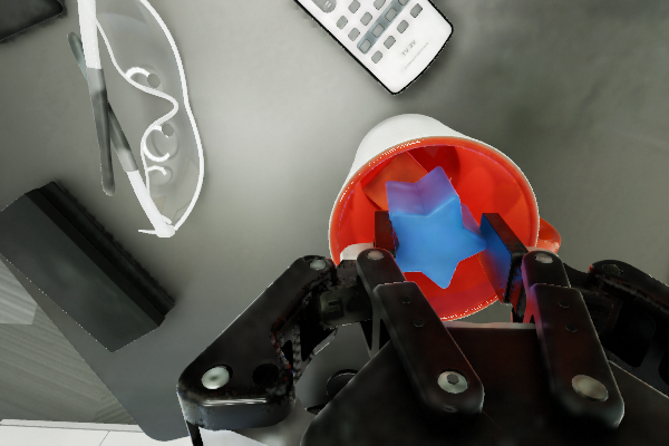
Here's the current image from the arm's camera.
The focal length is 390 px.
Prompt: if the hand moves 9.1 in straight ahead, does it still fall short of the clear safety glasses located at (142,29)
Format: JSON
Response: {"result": false}

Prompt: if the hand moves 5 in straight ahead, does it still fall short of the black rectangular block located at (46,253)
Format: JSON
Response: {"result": false}

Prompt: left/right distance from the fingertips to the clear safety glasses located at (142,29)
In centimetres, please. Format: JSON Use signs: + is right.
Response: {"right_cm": -16.4}

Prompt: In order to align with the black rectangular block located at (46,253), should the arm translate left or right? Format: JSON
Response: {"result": "left"}

